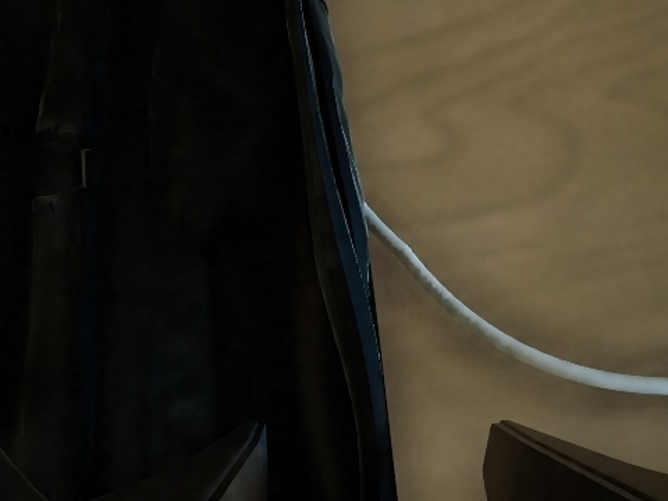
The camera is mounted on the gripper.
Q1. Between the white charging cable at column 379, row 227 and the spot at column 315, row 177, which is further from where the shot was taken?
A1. the white charging cable at column 379, row 227

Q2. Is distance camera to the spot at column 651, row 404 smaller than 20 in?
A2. yes

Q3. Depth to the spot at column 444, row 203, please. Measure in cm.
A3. about 18.1 cm

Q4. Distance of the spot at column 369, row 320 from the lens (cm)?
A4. about 13.9 cm

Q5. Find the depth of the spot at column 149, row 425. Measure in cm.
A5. about 14.6 cm

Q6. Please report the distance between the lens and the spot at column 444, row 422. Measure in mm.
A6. about 170 mm

